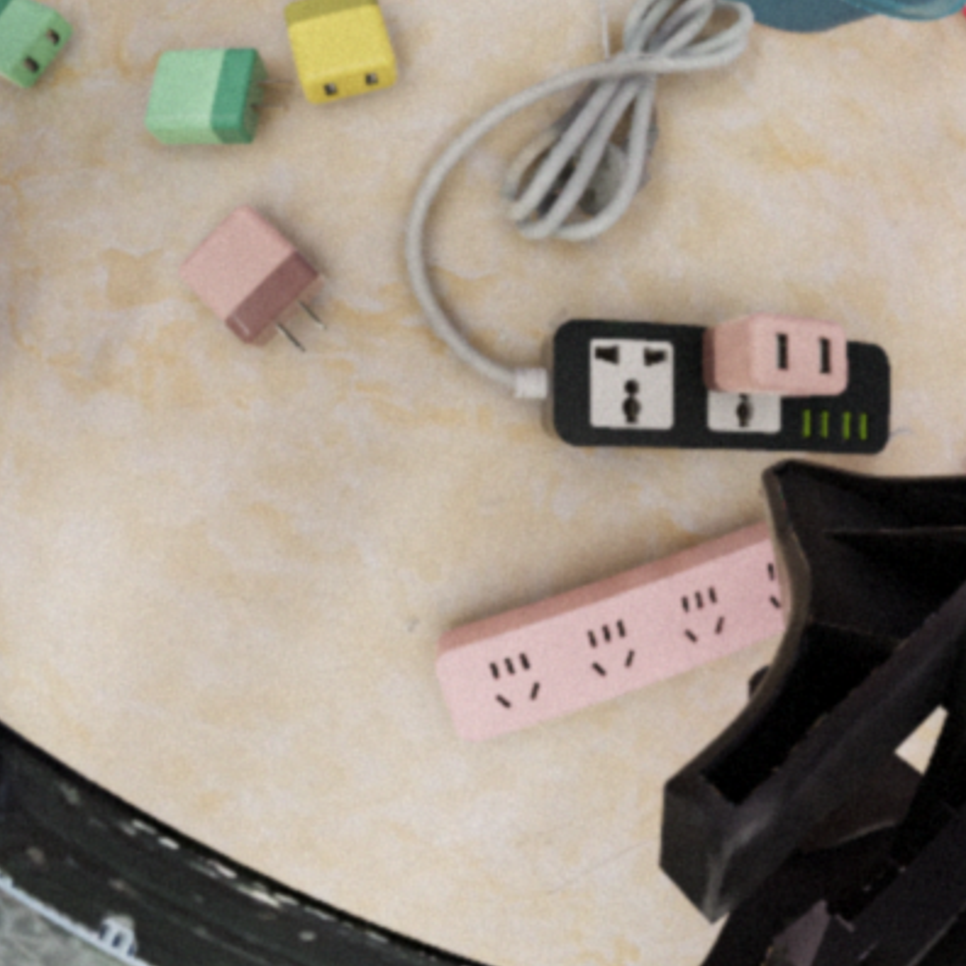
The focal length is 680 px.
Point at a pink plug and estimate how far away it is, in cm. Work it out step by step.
Location: (264, 296)
Edge pixels: (225, 324), (298, 251)
Apparent span = sqrt((298 - 225)**2 + (324 - 251)**2) = 103 px
Real span ~ 4.1 cm
Depth = focal length * real span / apparent span = 680 * 4.1 / 103 = 27.1 cm
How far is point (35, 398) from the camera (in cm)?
28.8
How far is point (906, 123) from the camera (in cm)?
24.6
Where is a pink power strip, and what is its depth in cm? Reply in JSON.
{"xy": [701, 620], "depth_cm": 26.2}
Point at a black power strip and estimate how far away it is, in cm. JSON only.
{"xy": [598, 406], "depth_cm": 24.8}
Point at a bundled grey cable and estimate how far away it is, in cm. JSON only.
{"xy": [579, 169], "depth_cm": 22.5}
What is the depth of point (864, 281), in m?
0.263
